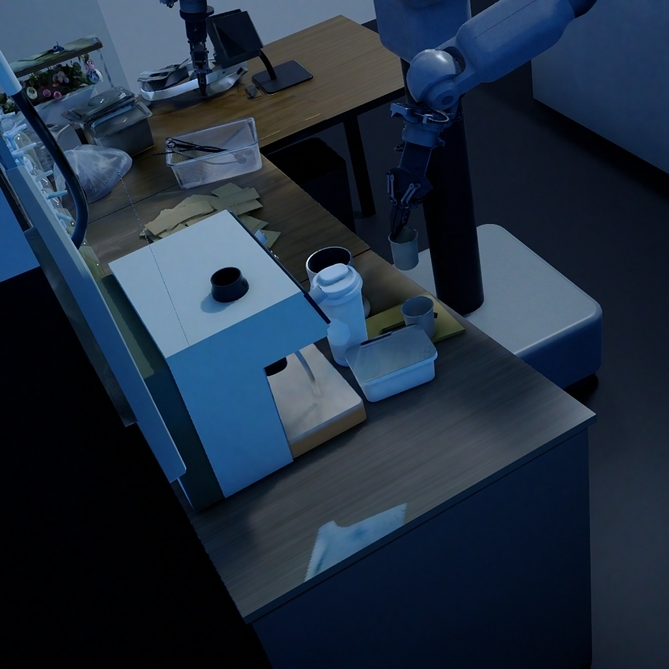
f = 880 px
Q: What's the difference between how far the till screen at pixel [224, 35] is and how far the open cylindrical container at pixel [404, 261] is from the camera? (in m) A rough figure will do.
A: 0.8
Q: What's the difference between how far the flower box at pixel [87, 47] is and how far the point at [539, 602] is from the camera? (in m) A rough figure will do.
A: 0.8
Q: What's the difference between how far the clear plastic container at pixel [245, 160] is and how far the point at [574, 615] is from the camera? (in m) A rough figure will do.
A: 0.5
